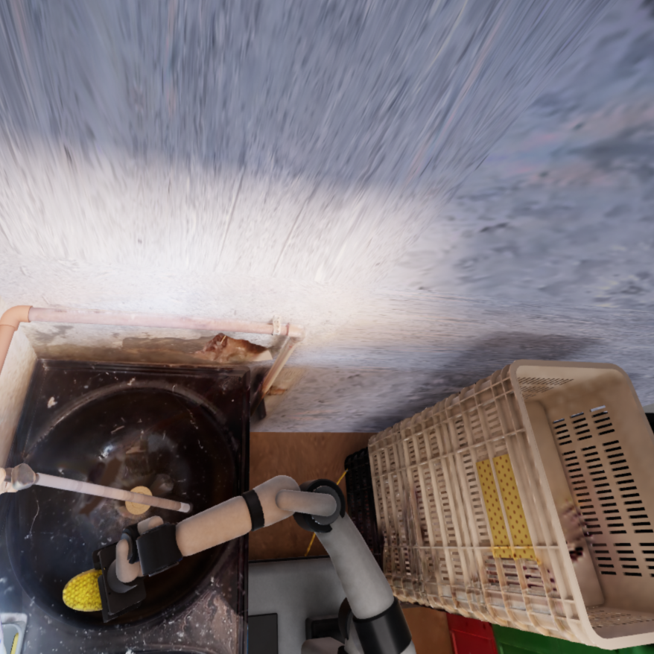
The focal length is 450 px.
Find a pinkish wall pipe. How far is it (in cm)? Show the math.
Position in the image: (254, 325)
Edges: (29, 313), (275, 328)
Size in pixels = sqrt((275 - 29)**2 + (328 - 313)**2) = 246 px
Real size ~ 46.5 cm
Distance = focal length * real size / size in pixels = 450 * 46.5 / 246 = 85.1 cm
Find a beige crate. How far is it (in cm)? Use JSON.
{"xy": [526, 488], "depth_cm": 94.7}
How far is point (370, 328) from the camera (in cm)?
102.7
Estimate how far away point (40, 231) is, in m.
0.662
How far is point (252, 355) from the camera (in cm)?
117.8
